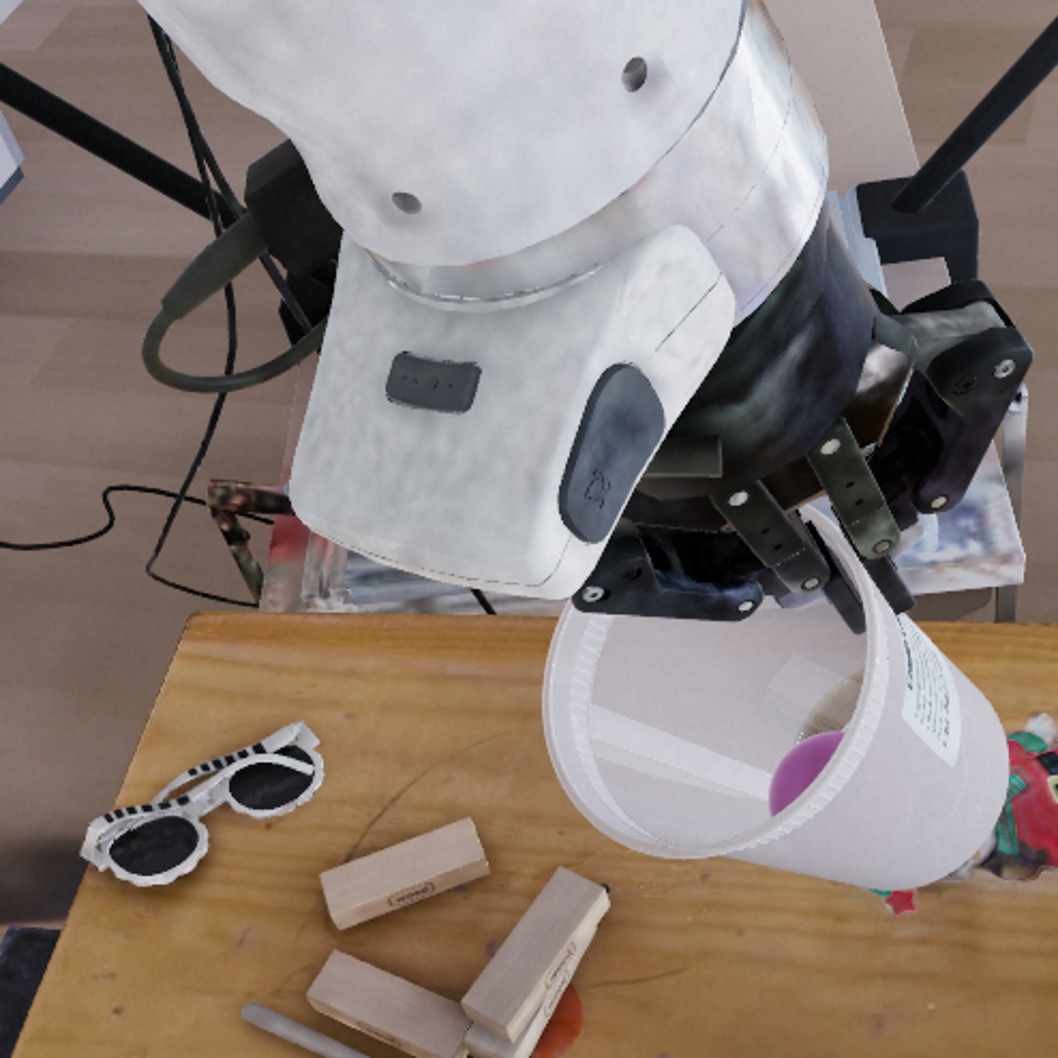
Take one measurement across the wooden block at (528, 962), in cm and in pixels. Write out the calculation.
Physical span ≈ 7.7 cm
Edges: (484, 1026), (587, 880)
Span in the image = sqrt((587 - 484)^2 + (1026 - 880)^2) = 179 px
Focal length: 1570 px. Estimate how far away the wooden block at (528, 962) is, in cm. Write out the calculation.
Depth = focal length * physical span / span in the image = 1570 * 7.7 / 179 = 67.5 cm
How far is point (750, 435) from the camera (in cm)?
33.4
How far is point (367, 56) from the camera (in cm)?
23.2
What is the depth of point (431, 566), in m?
0.291
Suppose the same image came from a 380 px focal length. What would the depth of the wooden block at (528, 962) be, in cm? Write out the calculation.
Depth = focal length * physical span / span in the image = 380 * 7.7 / 179 = 16.3 cm
